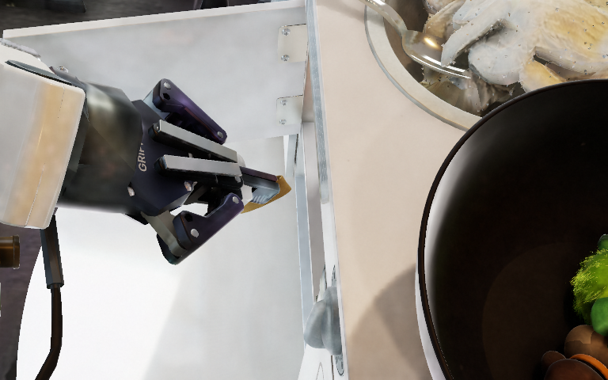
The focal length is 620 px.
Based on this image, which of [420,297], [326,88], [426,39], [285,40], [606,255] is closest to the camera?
[420,297]

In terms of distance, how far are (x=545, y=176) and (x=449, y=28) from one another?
16.0 cm

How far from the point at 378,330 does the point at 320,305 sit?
0.050 meters

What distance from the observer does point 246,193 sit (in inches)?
16.42

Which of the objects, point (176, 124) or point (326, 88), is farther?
point (176, 124)

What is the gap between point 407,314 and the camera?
0.918ft

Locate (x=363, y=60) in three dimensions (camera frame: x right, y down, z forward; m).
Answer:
(0.034, -0.074, 0.354)

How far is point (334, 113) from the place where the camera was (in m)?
0.334

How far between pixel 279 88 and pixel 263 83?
0.019 meters

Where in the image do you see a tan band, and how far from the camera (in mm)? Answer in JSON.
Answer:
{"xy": [249, 207], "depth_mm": 459}

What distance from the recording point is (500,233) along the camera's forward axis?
0.265m

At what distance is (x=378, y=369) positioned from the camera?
26.7 centimetres

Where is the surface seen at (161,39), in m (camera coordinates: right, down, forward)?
(-0.115, -0.123, 0.502)

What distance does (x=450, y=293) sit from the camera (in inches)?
9.68

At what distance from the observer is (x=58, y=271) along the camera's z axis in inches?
11.71

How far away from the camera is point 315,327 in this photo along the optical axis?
1.061 feet

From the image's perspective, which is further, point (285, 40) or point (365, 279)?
point (285, 40)

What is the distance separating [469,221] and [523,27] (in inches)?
4.89
